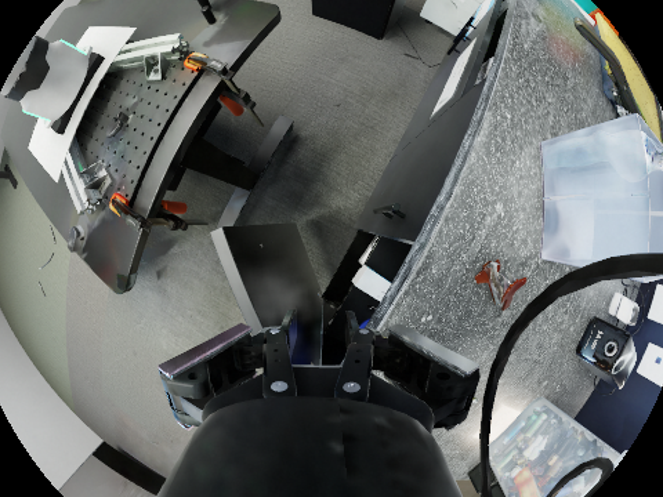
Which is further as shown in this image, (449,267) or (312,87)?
(312,87)

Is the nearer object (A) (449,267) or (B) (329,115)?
(A) (449,267)

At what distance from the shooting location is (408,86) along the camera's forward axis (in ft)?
3.33

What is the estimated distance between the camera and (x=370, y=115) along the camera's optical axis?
3.387 ft

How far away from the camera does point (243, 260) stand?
0.975ft

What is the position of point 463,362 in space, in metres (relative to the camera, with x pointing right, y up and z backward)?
(0.056, -0.048, -0.088)

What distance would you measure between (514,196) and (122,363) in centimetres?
205.3

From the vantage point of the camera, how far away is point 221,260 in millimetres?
268

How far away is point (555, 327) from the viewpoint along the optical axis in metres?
0.25

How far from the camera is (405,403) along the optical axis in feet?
0.24

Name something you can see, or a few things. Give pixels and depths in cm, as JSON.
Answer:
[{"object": "black box", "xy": [590, 347], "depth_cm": 22.5}, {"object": "white box", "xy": [363, 278], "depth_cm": 57.5}]

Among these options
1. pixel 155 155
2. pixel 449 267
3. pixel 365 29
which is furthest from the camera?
pixel 365 29

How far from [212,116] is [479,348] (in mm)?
1085

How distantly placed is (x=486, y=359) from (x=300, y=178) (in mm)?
980

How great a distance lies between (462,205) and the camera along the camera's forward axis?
0.23m

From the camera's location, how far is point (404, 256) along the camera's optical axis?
0.62 meters

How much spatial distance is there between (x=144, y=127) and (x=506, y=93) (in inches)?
20.77

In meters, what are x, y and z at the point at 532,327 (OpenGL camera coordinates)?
(0.270, -0.106, -0.248)
